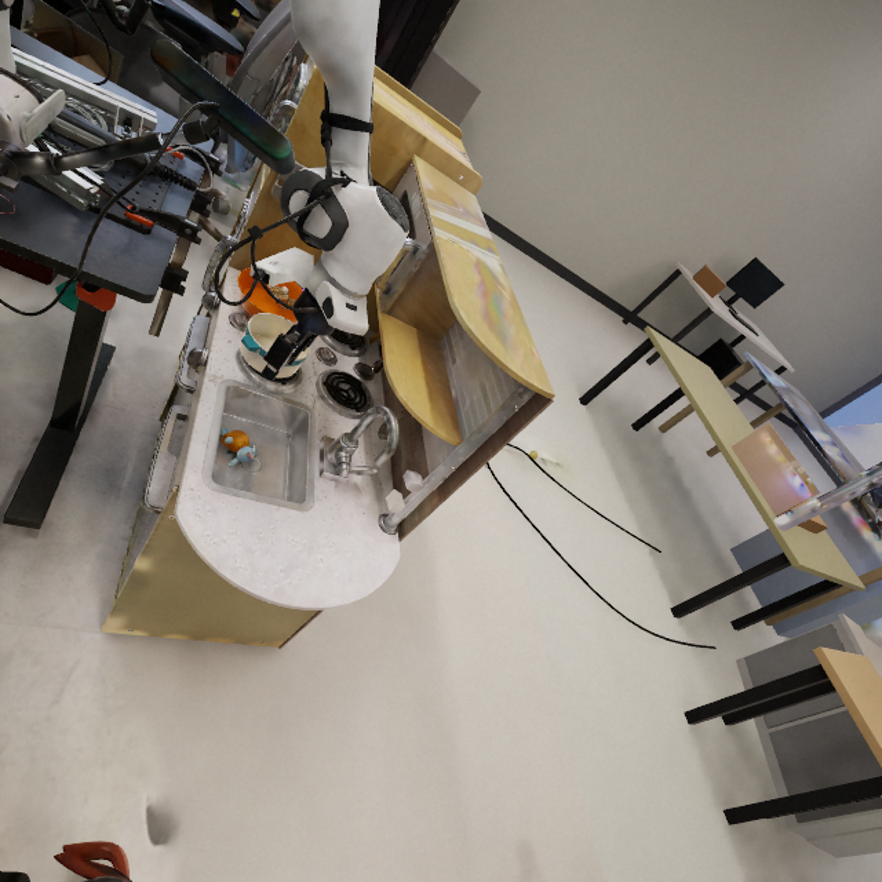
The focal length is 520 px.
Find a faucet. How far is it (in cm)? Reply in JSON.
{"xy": [374, 415], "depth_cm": 90.0}
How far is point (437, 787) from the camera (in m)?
1.32
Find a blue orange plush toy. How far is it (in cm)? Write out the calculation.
Position in the image: (236, 441)
Opposite edges: (236, 430), (242, 462)
Span in pixels = √((242 − 236)² + (462 − 430)²) = 33 px
Actual span ≈ 6.1 cm
Depth = focal length × actual span ÷ span in pixels = 520 × 6.1 ÷ 33 = 96.1 cm
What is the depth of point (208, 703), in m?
1.14
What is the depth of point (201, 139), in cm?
56.9
